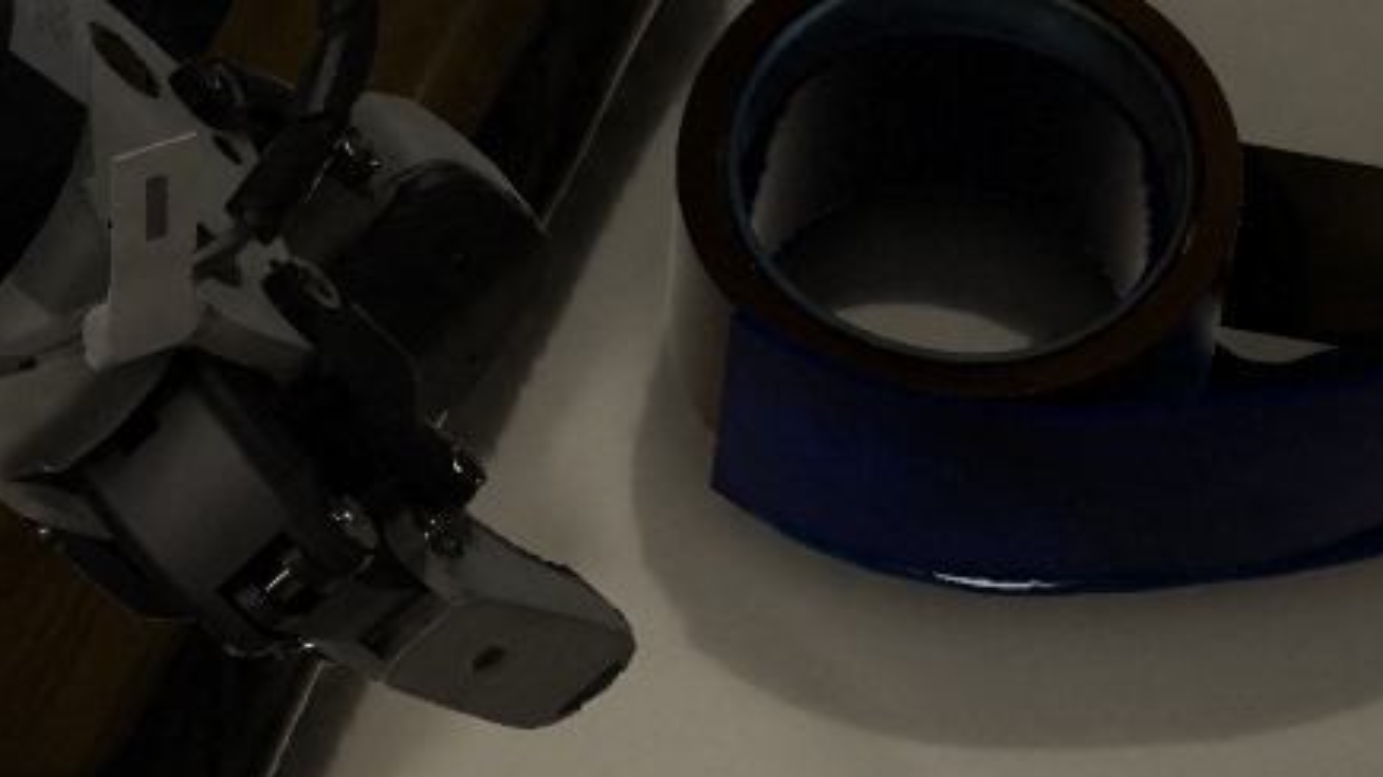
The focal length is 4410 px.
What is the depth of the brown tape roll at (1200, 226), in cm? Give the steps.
Physical size ~ 9.2 cm
Edge pixels: (672, 218), (1240, 218)
Size in the image = 1240 - 672 = 568 px
Depth = focal length * physical size / size in the image = 4410 * 9.2 / 568 = 71.4 cm
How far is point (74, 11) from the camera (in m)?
0.531
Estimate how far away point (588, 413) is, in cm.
76.3
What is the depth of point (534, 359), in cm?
76.9
